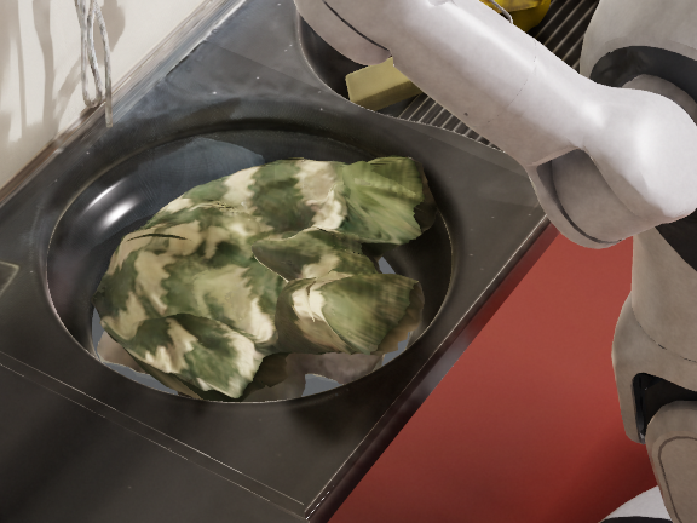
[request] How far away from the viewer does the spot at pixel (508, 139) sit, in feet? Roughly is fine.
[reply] Close to 6 feet.
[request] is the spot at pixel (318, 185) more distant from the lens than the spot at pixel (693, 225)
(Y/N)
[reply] Y
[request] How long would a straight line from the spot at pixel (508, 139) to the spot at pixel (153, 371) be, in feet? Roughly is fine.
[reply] Close to 2 feet.
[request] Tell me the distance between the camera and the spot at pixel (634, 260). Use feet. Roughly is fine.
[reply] Close to 8 feet.
